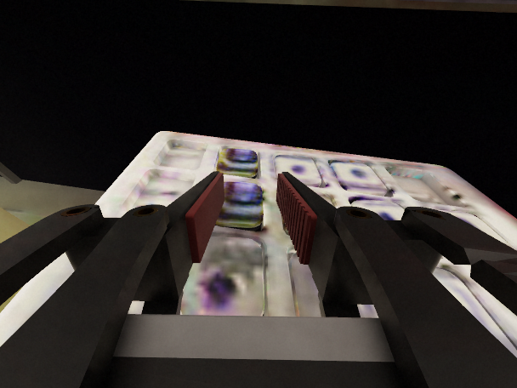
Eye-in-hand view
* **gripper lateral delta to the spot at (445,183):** 8 inches right
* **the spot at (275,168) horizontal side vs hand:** Right
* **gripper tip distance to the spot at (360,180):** 5 inches
